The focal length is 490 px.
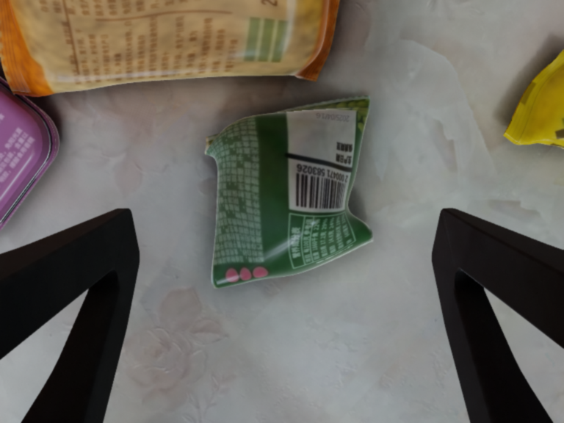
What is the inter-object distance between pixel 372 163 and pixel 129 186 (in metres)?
0.089

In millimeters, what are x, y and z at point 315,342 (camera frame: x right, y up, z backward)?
(13, -51, -192)

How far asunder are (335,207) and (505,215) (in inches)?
2.86

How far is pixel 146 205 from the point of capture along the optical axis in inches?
7.18

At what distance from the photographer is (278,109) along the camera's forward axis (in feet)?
0.574

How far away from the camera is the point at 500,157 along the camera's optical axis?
17.8 cm

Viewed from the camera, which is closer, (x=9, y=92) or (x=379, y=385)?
(x=9, y=92)

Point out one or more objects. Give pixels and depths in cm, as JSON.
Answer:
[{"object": "green snack packet", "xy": [285, 212], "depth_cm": 15.1}]

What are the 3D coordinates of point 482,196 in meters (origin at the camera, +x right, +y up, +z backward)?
(0.073, 0.006, -0.180)

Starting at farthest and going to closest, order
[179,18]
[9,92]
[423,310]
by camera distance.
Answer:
1. [423,310]
2. [9,92]
3. [179,18]

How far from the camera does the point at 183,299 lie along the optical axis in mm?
189

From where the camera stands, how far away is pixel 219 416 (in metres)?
0.199

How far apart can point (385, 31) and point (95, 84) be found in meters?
0.099

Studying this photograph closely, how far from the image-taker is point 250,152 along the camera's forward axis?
6.04 inches

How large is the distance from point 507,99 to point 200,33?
108mm

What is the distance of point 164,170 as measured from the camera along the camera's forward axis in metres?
0.180

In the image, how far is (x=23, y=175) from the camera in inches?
6.55
